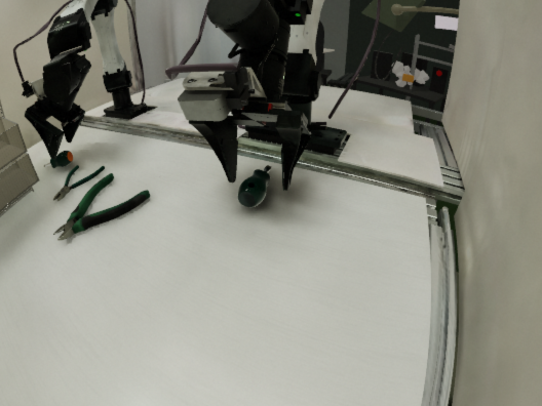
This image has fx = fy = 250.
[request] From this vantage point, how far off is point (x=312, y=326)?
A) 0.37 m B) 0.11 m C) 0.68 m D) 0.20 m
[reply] D
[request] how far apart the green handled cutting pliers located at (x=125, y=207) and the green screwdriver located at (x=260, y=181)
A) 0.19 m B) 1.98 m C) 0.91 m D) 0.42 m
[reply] A
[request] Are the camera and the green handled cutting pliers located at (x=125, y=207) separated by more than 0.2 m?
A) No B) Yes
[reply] B
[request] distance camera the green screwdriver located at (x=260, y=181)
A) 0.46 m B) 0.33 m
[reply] B
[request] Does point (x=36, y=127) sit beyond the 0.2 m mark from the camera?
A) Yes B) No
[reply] A
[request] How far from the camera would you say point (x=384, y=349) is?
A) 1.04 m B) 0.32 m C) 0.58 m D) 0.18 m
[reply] D
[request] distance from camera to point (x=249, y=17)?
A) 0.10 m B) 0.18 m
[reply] B
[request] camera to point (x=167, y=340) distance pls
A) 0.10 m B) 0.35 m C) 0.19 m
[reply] C
